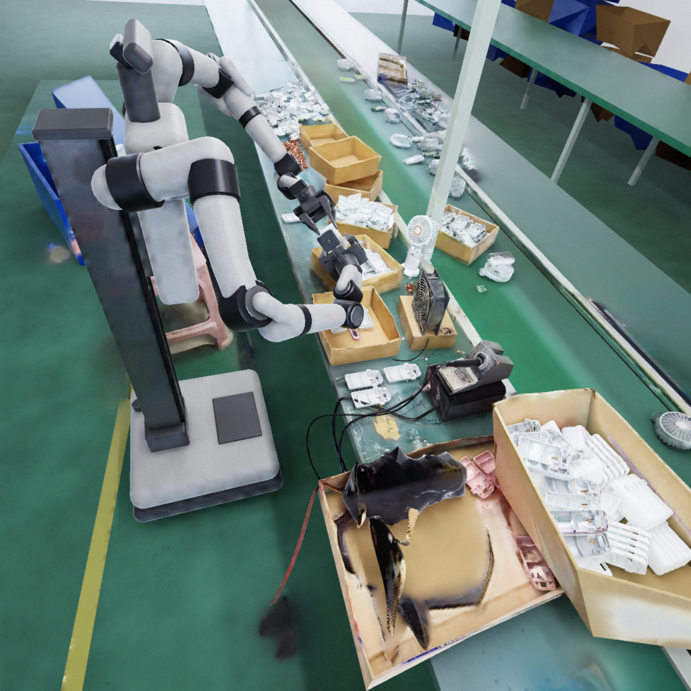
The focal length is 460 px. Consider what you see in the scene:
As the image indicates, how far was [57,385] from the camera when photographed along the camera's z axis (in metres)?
1.91

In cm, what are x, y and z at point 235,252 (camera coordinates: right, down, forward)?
(-19.1, -16.2, 79.6)

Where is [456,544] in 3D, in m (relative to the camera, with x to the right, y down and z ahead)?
(0.205, 0.368, 0.846)

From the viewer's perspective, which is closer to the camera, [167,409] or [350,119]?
[167,409]

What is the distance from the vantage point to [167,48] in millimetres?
921

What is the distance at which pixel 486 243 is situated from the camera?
1.52 meters

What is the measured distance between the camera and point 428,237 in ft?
4.30

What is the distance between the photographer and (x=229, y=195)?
31.20 inches

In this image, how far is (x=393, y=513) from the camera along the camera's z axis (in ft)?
2.70

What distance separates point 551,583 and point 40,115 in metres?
1.25

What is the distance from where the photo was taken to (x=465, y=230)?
158.5 centimetres

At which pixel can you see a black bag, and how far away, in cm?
[397, 474], 82.7 cm

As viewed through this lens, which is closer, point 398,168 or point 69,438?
point 69,438

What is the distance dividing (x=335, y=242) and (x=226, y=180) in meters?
0.34

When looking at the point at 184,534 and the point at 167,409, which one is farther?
the point at 184,534

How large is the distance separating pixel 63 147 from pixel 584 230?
5.452 ft

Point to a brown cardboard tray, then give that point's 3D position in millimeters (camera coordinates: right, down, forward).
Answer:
[361,349], at (38, 11, 1106)

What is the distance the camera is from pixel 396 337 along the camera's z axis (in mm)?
1152

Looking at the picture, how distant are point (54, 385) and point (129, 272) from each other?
1164 millimetres
